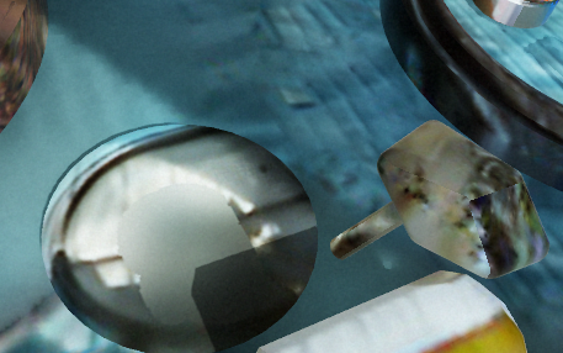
Prompt: What distance is the small steel bearing at [526, 1] from the camera at? Answer in cm.
Response: 22.5

Prompt: Is it the shiny silver disc at [202, 247] or pixel [155, 59] that's closer to the camera?
Response: shiny silver disc at [202, 247]

Prompt: How far is pixel [175, 211] from where the picture was taken? Answer in cm.
Response: 15.7

